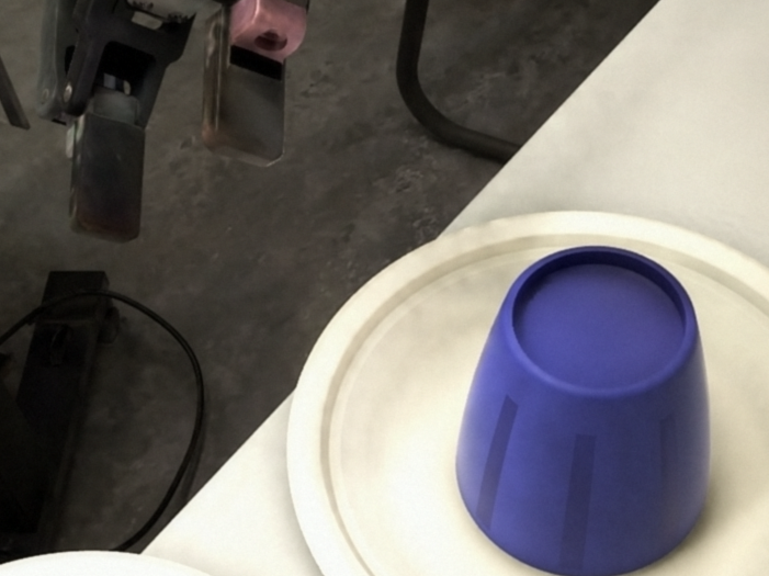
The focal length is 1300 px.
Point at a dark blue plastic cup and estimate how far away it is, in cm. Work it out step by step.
Position in the image: (622, 387)
Endpoints: (463, 411), (710, 411)
Size in pixels = 710 - 463 = 247 px
Actual size ≈ 6.9 cm
Distance = focal length · actual size / size in pixels = 1300 · 6.9 / 247 = 36.3 cm
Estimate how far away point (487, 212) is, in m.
0.475
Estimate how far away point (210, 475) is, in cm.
144.3
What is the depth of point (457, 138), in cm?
165.2
